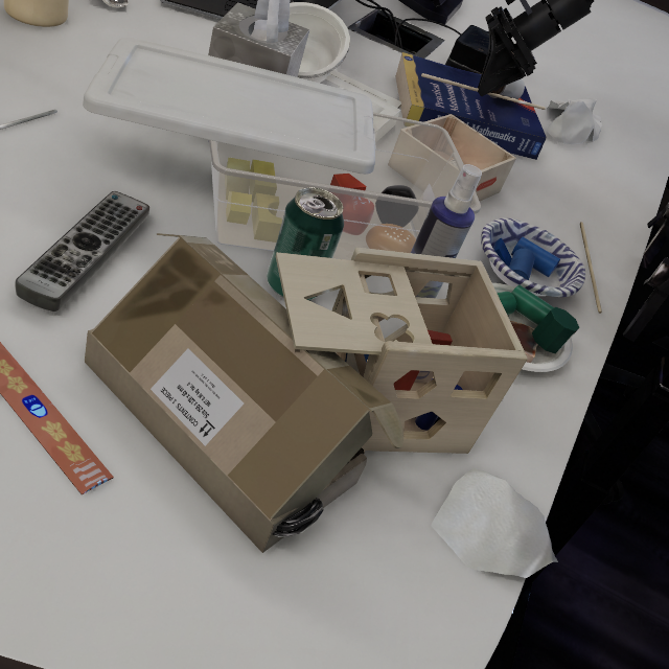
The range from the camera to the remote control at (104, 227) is 892 mm.
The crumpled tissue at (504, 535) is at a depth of 754 mm.
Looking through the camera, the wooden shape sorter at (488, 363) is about 732 mm away.
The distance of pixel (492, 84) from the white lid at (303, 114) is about 461 mm.
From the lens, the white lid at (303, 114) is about 991 mm away.
